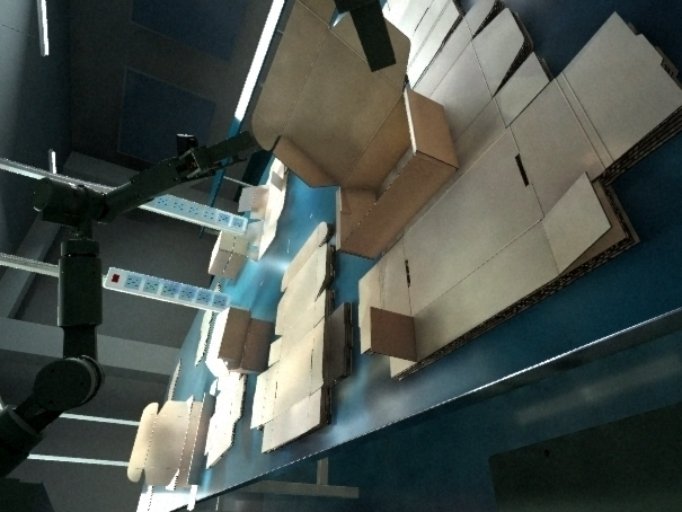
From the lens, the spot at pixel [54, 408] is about 558 millimetres away.
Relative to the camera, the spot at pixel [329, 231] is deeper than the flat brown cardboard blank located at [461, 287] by 394 millimetres.
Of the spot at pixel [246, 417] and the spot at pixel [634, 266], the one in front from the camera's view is the spot at pixel [634, 266].
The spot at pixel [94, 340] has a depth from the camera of 685 millimetres.
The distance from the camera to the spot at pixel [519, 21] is 430 millimetres.
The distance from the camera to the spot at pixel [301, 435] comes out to 643 millimetres.
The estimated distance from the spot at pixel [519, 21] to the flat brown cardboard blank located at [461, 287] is 278 millimetres.
